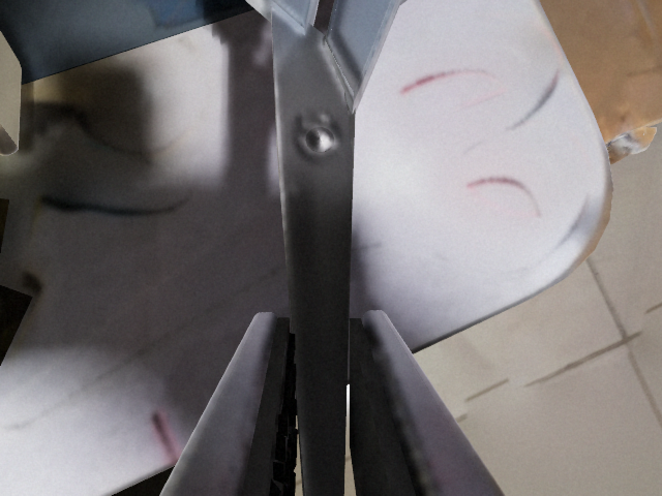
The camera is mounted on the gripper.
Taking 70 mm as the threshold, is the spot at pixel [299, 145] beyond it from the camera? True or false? true
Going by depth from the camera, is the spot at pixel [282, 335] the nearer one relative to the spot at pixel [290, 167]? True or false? true
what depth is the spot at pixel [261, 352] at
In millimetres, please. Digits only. 69
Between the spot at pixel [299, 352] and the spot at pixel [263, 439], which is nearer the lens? spot at pixel [263, 439]
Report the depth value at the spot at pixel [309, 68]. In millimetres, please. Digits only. 108
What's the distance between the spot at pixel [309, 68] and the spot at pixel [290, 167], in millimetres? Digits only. 24
